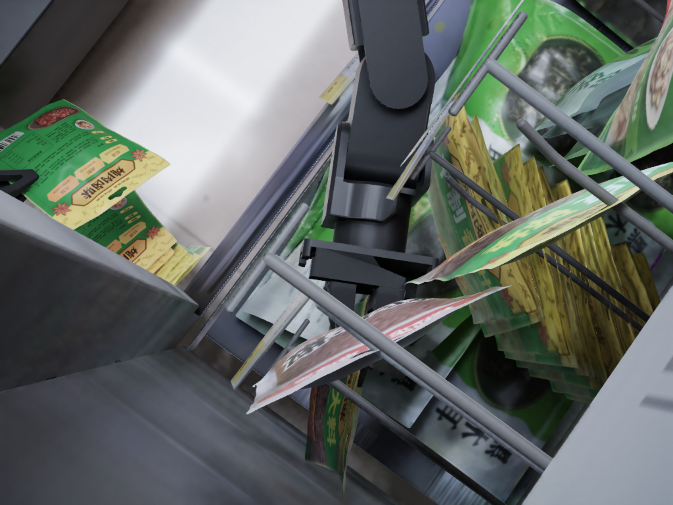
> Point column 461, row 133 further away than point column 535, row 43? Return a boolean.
false
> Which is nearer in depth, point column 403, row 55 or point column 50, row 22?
point column 403, row 55
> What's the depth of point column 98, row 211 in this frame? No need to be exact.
41 inches
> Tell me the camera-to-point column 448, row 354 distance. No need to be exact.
41 inches
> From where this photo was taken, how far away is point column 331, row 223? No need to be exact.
32 inches
